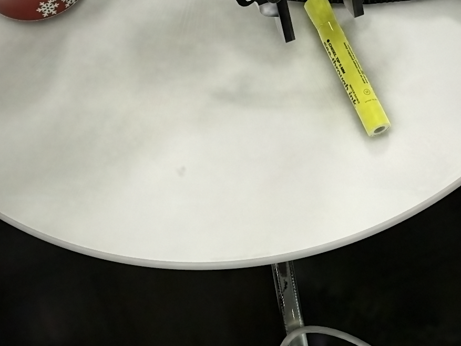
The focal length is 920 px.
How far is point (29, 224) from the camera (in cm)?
65.4
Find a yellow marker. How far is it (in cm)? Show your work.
Position in the image: (329, 31)
Opposite edges: (325, 22), (381, 133)
Size in pixels = √((381 − 325)² + (133 − 22)²) = 124 px
True size ≈ 9.2 cm
Distance = focal length × true size ÷ size in pixels = 920 × 9.2 ÷ 124 = 68.3 cm
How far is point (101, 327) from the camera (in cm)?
133.6
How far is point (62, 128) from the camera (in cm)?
68.2
